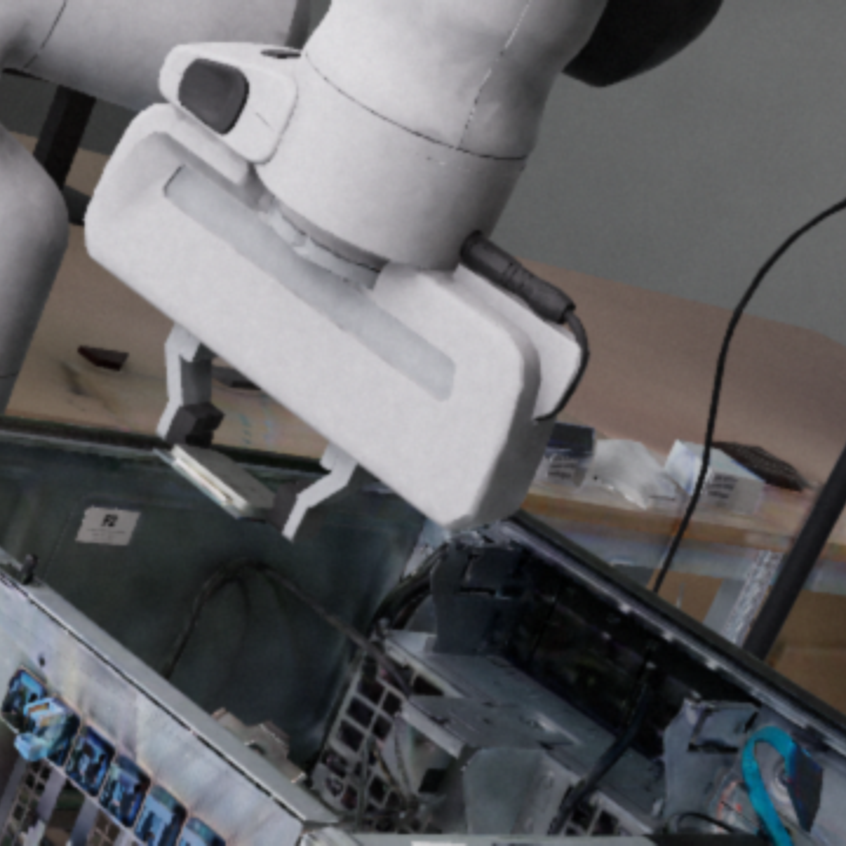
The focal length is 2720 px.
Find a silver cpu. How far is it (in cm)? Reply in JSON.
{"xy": [222, 473], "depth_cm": 101.7}
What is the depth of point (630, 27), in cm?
100.4
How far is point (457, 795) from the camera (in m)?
1.283
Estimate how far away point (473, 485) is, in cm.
93.8
